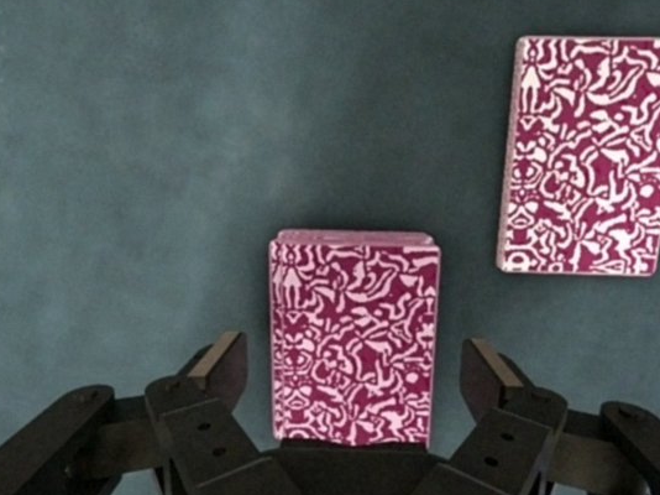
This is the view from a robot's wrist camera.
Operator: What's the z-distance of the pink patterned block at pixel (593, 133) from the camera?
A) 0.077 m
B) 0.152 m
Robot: B)
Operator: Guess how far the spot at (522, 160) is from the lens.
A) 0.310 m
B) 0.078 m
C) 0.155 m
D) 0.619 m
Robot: C)
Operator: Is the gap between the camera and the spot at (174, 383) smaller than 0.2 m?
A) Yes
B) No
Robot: A)
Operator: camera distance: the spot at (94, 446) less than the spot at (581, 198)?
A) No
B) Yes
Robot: B)
